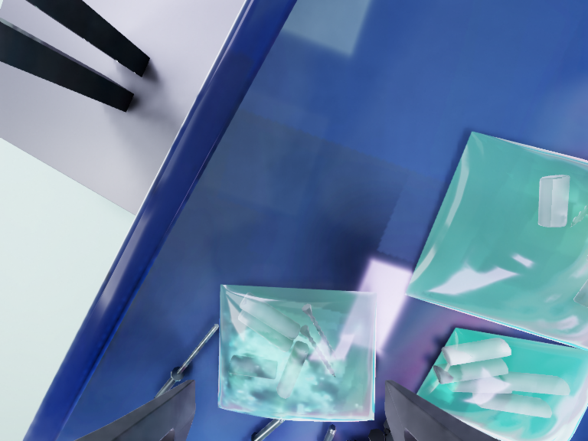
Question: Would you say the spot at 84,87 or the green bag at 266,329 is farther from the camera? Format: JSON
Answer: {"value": "spot at 84,87"}

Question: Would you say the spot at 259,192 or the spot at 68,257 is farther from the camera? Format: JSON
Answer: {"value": "spot at 68,257"}

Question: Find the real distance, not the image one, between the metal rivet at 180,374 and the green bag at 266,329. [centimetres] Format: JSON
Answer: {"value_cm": 4.7}

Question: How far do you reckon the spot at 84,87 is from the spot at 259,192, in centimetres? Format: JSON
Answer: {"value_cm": 58.5}

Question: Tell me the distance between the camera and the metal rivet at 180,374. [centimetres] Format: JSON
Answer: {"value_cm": 8.9}

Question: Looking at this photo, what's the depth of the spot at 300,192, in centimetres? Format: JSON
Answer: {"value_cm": 7.7}

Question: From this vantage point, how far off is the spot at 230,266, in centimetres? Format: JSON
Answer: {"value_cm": 8.3}

